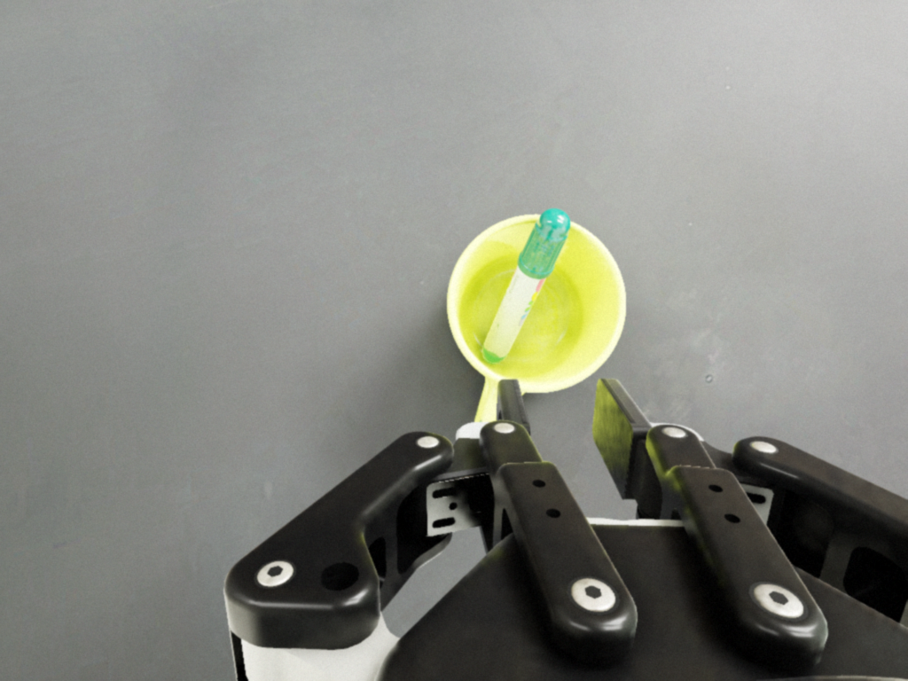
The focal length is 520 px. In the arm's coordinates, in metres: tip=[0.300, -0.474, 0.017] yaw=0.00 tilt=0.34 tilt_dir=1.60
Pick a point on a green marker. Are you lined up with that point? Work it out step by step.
Green marker: at (497, 346)
Spot straight below the gripper: (528, 391)
Error right in the picture ≈ -0.012 m
Error up in the picture ≈ 0.022 m
Picture right, in the arm's axes = (cos(yaw), sin(yaw)) = (cos(0.00), sin(0.00)) = (1.000, 0.000)
Picture up, in the arm's axes = (-sin(yaw), cos(yaw)) = (0.000, 1.000)
Move = error right × picture right + error up × picture up = -0.012 × (1.000, 0.000) + 0.022 × (0.000, 1.000) = (-0.012, 0.022) m
New position = tip + move = (0.300, -0.474) + (-0.012, 0.022) = (0.288, -0.452) m
Distance to move = √((-0.012)² + 0.022²) = 0.025 m
Lined up (within 0.02 m)? 0.025 ≥ 0.02, so no
